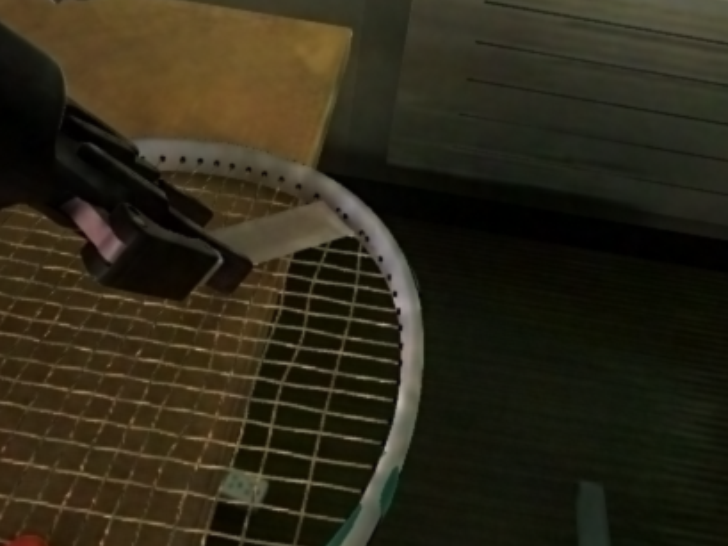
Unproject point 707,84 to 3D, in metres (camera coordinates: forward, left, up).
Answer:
(1.426, -0.651, 0.357)

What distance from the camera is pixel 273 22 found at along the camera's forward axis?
68.3 centimetres

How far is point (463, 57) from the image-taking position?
4.756ft

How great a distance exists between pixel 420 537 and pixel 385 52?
931 mm

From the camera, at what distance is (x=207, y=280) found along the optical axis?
35.6cm

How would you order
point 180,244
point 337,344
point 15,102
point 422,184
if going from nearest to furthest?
point 15,102 → point 180,244 → point 337,344 → point 422,184

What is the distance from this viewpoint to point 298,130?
0.546m

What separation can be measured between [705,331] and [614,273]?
0.231 meters

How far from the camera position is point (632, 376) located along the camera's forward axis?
4.852ft

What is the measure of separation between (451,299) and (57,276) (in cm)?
123.1

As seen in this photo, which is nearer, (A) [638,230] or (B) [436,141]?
(B) [436,141]

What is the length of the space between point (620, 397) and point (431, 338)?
1.227 ft

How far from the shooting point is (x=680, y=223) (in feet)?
5.600

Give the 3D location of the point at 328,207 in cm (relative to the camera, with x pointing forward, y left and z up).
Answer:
(45.6, 2.1, 4.0)

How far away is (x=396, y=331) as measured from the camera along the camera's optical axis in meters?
1.493

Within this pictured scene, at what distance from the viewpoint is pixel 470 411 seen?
1361 millimetres

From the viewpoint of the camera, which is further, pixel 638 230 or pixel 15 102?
pixel 638 230
